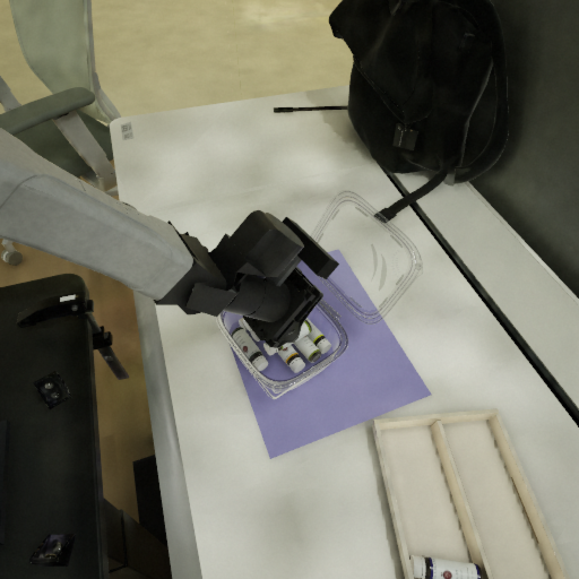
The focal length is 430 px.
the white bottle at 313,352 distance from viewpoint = 26.2 in
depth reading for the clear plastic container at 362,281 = 25.7 in
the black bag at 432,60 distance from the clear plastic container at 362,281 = 18.7 in
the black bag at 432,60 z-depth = 32.1 in
